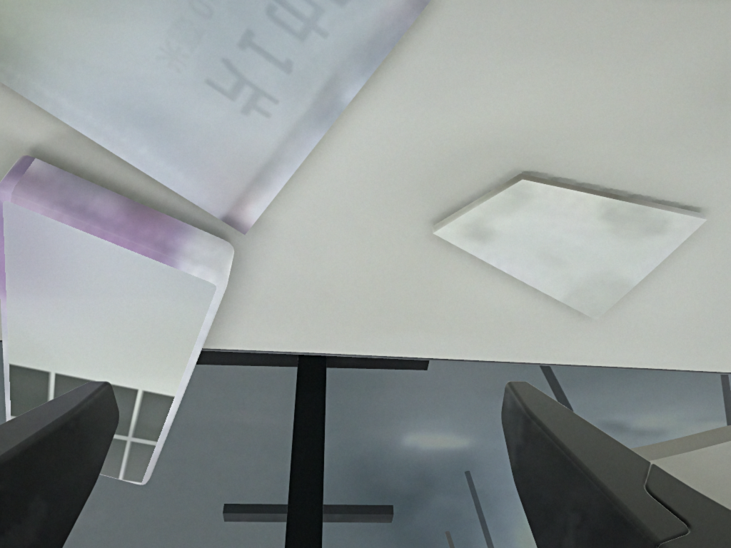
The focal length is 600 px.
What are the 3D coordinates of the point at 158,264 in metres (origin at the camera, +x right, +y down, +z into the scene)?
(-0.061, -0.003, 0.174)

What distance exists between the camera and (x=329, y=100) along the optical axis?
0.158m

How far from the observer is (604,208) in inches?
7.24

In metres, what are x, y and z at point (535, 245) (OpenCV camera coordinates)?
(0.055, -0.009, 0.191)

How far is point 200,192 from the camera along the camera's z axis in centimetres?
17.6

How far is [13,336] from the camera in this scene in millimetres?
194

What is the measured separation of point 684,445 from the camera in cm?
88.8

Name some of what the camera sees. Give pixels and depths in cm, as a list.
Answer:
- flat white slab (593, 237): 19.0 cm

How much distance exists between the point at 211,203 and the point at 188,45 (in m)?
0.050

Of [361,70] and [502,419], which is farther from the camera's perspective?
[361,70]

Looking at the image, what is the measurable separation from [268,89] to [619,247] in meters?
0.121

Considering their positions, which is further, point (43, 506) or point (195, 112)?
point (195, 112)

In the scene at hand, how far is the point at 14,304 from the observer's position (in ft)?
0.604

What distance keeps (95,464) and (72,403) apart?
0.046 feet

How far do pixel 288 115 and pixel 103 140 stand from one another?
52 millimetres

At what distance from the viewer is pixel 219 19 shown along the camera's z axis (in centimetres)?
13.9

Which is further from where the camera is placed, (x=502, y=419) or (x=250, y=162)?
(x=250, y=162)

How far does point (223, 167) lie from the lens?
0.555 feet
